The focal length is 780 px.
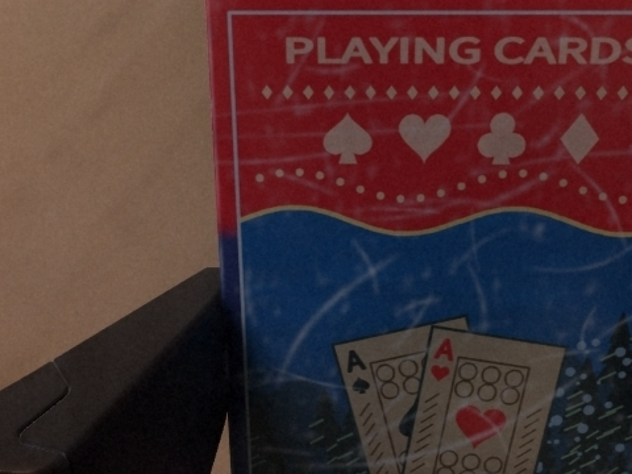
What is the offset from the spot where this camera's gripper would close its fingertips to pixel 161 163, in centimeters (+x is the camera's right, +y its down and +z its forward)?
(-5.7, -2.9, 9.4)

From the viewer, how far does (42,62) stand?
0.654ft

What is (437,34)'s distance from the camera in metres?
0.087

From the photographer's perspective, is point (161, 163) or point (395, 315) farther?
point (161, 163)

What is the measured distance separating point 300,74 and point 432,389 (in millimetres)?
43

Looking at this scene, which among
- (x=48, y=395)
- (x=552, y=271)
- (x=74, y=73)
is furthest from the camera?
(x=74, y=73)

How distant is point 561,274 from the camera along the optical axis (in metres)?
0.094

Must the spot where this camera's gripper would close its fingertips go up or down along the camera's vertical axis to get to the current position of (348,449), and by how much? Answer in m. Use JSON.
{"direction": "down", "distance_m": 0.019}

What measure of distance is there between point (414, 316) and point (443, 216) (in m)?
0.013

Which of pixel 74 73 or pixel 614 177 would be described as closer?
pixel 614 177

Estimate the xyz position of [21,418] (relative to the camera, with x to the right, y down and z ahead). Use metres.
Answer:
(-0.025, 0.015, 0.067)

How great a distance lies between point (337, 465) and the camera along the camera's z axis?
0.341ft

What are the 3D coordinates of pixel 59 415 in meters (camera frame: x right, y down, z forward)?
(-0.022, 0.015, 0.068)

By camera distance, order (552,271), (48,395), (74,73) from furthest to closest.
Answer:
1. (74,73)
2. (552,271)
3. (48,395)

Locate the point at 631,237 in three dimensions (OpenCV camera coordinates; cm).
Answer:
(3.8, 0.0, 9.2)

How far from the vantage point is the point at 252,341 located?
0.100 m

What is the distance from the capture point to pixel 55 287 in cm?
21.8

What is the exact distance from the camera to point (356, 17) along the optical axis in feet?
0.286

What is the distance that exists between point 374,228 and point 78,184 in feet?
0.441

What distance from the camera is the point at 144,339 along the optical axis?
0.084m

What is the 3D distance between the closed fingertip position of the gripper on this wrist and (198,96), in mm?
109

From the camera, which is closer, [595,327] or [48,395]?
[48,395]

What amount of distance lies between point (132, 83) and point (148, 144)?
0.052ft

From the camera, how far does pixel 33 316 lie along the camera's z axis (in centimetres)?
22.1

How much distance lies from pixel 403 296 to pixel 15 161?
145 millimetres

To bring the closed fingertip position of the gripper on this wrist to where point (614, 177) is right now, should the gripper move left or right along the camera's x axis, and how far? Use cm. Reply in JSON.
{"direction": "right", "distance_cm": 1.8}
